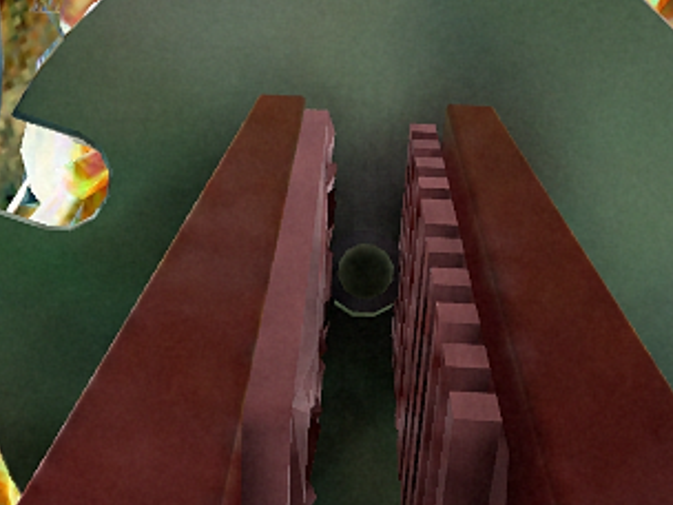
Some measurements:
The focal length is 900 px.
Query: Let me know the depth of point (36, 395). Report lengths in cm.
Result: Depth: 8.5 centimeters.
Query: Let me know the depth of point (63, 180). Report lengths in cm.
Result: Depth: 9.4 centimeters.
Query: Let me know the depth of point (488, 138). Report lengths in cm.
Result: Depth: 6.7 centimeters.
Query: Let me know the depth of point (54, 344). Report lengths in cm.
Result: Depth: 8.5 centimeters.
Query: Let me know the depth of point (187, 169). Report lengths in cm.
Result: Depth: 8.7 centimeters.
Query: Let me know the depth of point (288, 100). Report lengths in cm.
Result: Depth: 7.3 centimeters.
